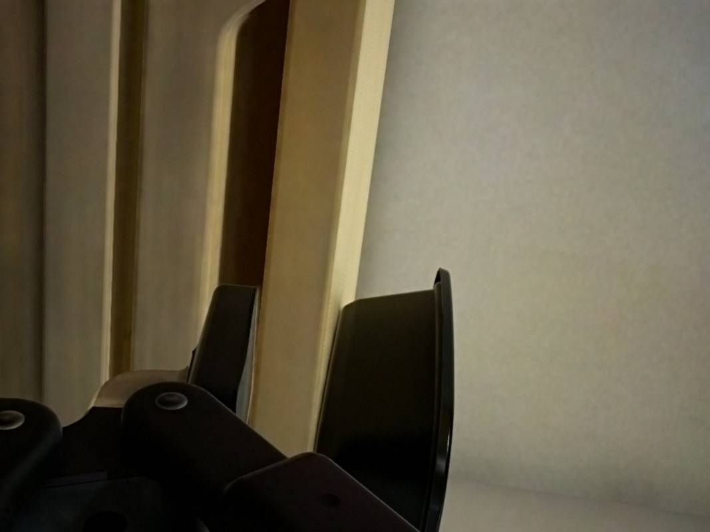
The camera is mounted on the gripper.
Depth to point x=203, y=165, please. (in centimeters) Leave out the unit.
25.2
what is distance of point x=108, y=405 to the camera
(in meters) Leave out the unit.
0.121
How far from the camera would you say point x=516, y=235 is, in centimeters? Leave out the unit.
83.5
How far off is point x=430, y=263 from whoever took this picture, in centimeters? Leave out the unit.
84.7
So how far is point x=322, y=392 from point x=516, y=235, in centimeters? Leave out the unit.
52.8
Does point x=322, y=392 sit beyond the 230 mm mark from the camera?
Yep.
